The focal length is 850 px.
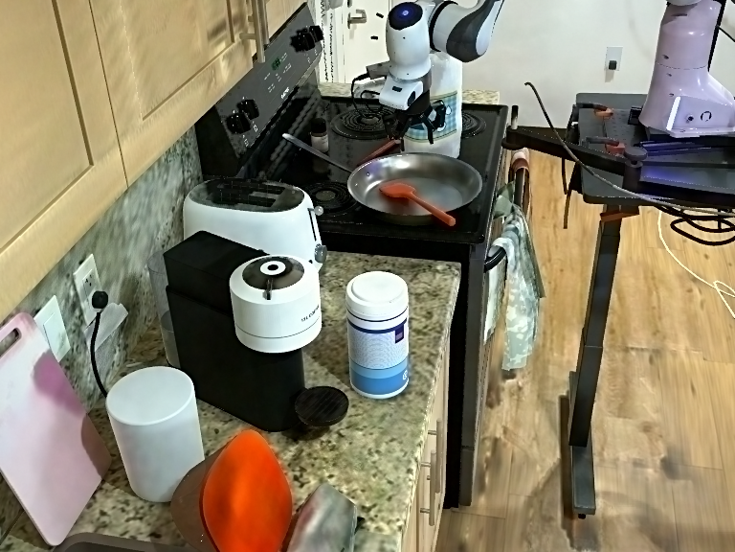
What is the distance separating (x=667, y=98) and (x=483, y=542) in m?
1.24

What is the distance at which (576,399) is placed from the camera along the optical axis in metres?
2.37

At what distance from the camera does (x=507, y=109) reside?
2.45 metres

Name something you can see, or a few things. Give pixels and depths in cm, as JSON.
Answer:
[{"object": "red utensil", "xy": [398, 191], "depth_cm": 198.8}, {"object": "cutting board", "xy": [45, 422], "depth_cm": 129.7}, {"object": "white cylinder", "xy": [167, 445], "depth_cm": 128.2}, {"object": "coffee maker", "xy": [259, 383], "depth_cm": 141.2}]

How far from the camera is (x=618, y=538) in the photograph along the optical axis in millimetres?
2305

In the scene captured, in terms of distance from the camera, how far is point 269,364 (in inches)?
54.57

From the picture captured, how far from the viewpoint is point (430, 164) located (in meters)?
2.10

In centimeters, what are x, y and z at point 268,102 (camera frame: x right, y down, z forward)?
(-24.2, -42.4, 207.9)

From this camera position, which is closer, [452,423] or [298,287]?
[298,287]

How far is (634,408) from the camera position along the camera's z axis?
8.926 ft

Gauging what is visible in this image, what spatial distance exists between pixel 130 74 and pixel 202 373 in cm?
66.8

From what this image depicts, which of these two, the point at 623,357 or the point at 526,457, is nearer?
the point at 526,457

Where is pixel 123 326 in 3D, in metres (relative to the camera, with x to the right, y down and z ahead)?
(-0.466, 0.096, 1.632)

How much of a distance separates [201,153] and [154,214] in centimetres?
23.7

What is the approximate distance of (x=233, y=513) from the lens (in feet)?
3.90

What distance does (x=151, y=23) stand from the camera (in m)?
1.00

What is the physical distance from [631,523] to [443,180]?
109.2 cm

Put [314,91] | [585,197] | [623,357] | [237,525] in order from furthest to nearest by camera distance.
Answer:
[623,357], [314,91], [585,197], [237,525]
